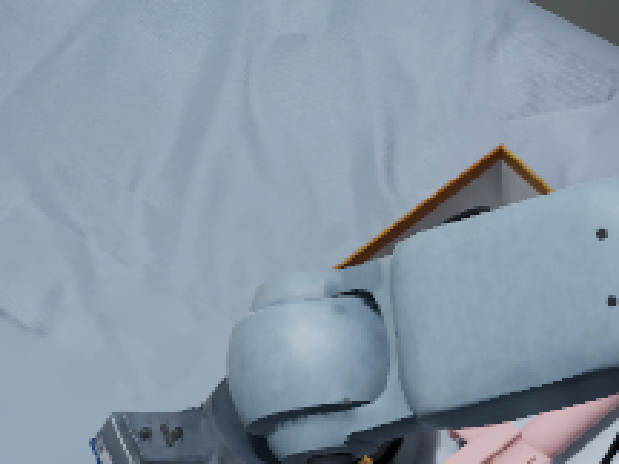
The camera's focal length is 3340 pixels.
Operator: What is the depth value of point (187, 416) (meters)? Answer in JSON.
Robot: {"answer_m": 1.76}
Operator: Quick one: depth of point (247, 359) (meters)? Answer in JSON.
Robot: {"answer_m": 1.71}
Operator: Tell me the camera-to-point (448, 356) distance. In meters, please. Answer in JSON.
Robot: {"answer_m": 1.65}
